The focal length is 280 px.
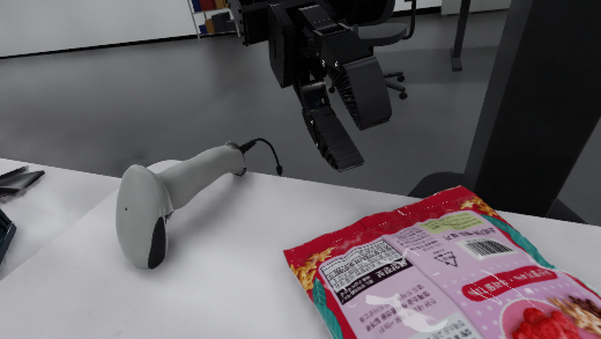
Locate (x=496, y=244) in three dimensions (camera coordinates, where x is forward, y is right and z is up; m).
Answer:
(0.196, 0.122, -0.047)

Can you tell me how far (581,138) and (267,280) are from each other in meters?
0.657

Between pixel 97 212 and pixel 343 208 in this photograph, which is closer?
pixel 343 208

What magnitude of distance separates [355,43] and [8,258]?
0.507 metres

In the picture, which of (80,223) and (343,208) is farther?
(80,223)

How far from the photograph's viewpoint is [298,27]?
0.849ft

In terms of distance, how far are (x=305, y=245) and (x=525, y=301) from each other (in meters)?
0.141

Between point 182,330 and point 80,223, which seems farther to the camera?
point 80,223

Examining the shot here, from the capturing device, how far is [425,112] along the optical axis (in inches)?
79.13

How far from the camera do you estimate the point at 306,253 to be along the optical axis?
23.8 centimetres

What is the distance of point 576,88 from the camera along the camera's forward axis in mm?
531

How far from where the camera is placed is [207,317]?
0.731 ft

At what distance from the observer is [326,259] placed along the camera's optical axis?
21.5 cm

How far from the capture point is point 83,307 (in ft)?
0.779

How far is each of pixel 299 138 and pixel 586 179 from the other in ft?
4.560

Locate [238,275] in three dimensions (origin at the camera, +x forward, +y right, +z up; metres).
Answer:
(0.251, -0.057, -0.094)

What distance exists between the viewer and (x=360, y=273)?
0.624 ft
